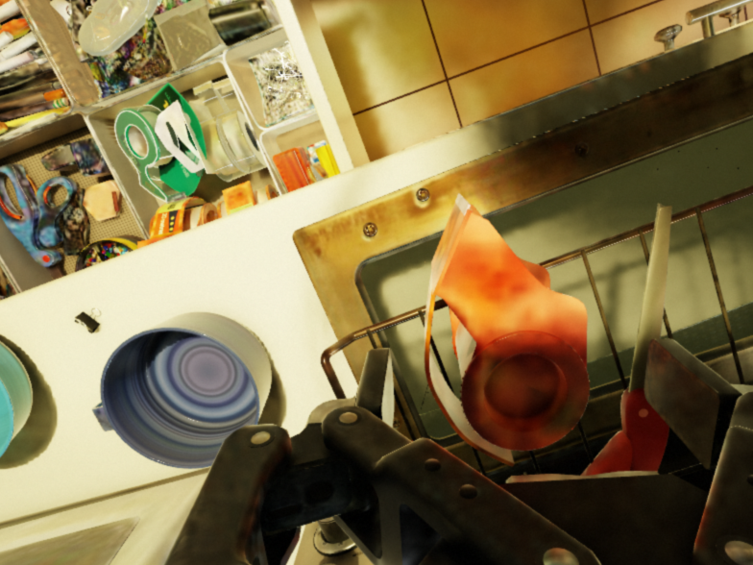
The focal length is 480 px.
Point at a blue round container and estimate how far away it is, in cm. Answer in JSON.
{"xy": [164, 365], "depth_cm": 37.4}
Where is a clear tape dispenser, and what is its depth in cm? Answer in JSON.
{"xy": [214, 108], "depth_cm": 50.7}
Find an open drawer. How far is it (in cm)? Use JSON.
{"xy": [327, 91], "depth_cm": 40.5}
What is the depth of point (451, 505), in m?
0.077
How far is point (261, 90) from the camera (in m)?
0.478
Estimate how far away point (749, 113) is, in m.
0.267
